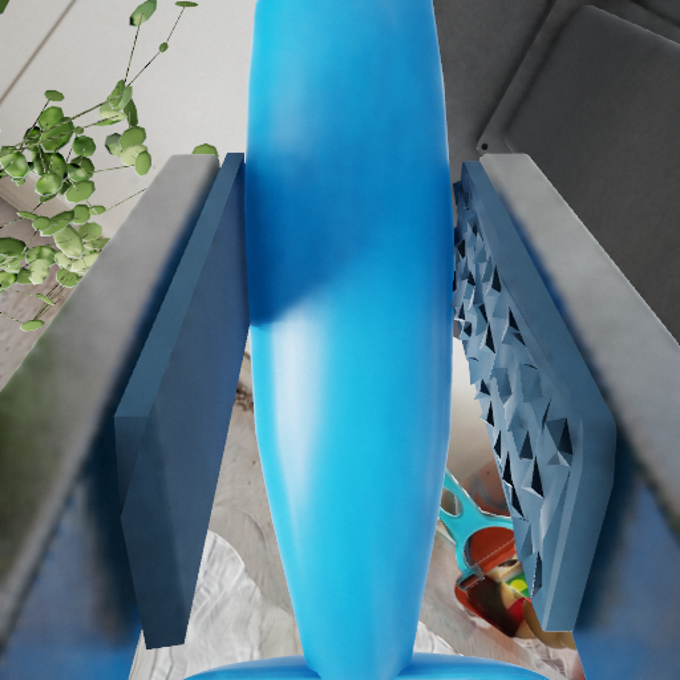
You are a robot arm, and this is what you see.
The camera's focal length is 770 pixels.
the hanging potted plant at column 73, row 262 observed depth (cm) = 29.0
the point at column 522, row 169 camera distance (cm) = 8.5
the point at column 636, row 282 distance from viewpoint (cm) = 41.5
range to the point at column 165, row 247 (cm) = 6.6
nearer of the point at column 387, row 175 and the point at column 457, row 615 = point at column 387, row 175
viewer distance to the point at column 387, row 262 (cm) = 8.5
